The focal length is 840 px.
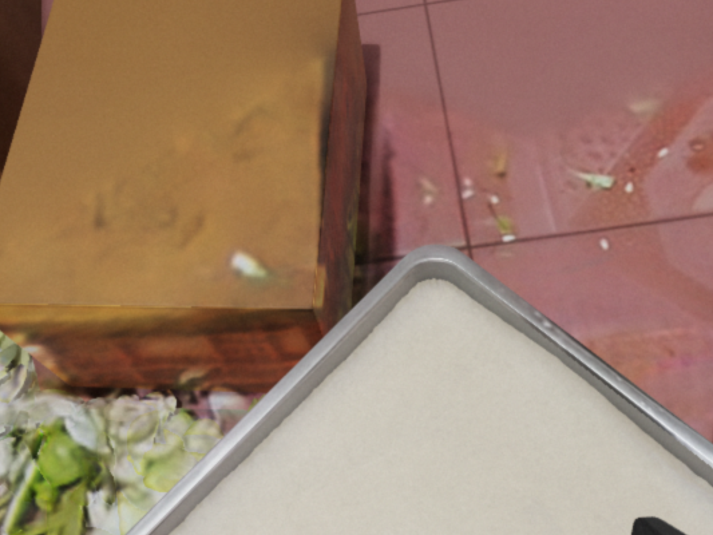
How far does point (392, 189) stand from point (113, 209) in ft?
1.295

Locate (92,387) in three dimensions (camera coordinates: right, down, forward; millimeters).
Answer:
(-317, 144, 998)

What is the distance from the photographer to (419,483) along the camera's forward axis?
2.014ft

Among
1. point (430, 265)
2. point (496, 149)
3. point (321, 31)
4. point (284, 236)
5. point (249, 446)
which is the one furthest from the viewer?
point (496, 149)

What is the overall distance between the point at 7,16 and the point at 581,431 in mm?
947

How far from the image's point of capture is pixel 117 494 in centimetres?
89.5

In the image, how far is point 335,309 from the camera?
872 millimetres

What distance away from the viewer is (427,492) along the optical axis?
2.002 ft

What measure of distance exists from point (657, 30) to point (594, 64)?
0.103m

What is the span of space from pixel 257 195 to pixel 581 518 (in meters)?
0.407

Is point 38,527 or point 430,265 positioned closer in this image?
point 430,265

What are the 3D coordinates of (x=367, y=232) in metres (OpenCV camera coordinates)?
(0.013, -0.045, 1.055)

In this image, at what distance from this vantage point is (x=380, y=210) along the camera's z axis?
1.066 meters

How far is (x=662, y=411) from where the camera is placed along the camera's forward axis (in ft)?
1.961

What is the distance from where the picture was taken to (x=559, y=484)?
1.978 feet

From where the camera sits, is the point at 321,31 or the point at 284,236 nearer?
the point at 284,236

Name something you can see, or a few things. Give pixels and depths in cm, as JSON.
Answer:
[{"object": "carton", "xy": [151, 228], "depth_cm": 79.4}]

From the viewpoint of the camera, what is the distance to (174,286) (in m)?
0.763
